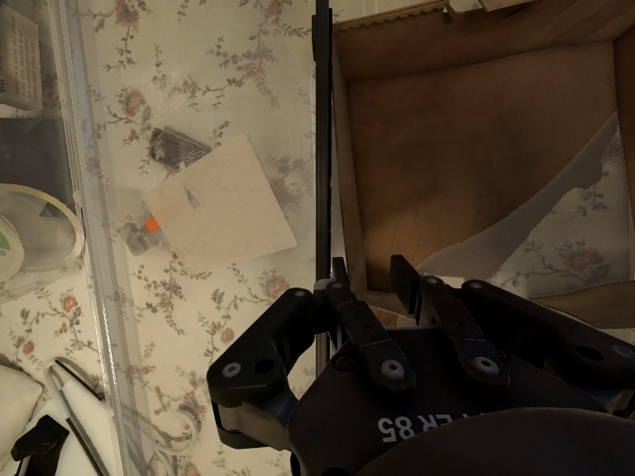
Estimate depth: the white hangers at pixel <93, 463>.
39.8 cm.
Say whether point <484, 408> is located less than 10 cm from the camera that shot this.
Yes.
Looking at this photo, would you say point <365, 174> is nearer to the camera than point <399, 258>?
No.
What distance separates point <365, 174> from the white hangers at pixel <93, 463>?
60.4 cm.
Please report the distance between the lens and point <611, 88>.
25.4 cm.
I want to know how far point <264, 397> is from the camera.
7.4 cm.
